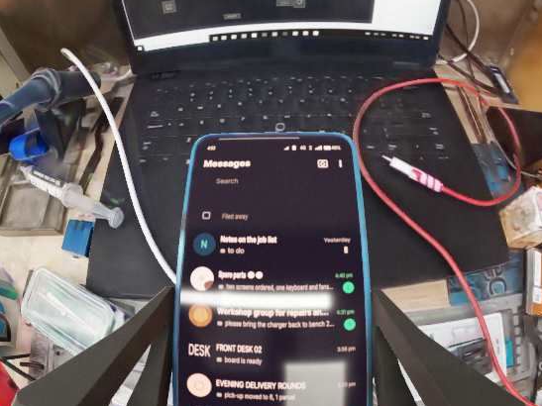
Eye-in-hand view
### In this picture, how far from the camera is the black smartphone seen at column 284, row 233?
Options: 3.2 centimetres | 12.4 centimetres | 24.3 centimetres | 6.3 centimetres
12.4 centimetres

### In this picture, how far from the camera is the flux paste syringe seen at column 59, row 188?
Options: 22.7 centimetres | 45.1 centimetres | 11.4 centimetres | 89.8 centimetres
22.7 centimetres

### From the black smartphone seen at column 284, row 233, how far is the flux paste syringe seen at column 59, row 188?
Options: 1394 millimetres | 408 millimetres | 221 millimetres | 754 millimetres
221 millimetres

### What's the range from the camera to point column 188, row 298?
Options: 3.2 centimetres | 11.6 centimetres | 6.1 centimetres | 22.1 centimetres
11.6 centimetres

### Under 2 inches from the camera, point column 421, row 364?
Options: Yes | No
No

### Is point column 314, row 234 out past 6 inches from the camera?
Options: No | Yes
No

